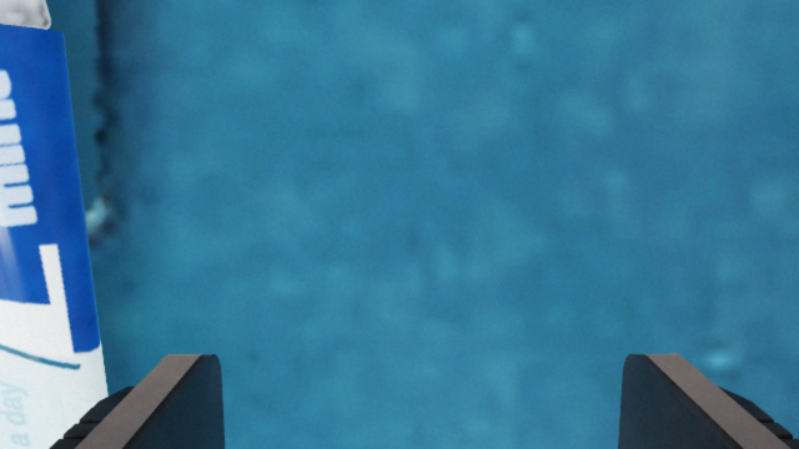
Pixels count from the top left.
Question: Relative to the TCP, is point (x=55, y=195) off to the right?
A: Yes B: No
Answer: B

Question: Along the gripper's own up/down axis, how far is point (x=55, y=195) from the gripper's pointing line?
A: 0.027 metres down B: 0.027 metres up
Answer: B

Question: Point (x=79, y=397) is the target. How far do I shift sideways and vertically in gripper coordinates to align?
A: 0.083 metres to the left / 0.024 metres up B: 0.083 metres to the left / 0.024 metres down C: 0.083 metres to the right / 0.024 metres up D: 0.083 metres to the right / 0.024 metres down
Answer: B

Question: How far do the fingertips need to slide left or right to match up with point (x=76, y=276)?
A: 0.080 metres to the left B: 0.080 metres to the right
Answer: A

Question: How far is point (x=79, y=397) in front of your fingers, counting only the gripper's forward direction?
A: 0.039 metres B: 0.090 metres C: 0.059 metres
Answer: C

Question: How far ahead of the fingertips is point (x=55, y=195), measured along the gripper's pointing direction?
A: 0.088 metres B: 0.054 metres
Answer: B

